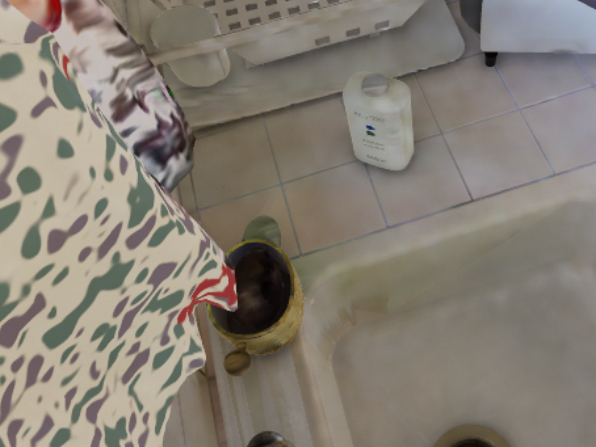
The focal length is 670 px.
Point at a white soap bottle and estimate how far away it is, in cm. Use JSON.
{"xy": [378, 117], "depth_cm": 77.7}
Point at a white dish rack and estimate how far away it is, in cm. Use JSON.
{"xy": [184, 39], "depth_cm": 95.1}
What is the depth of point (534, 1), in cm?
84.4
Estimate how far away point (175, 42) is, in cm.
94.1
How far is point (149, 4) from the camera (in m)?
0.927
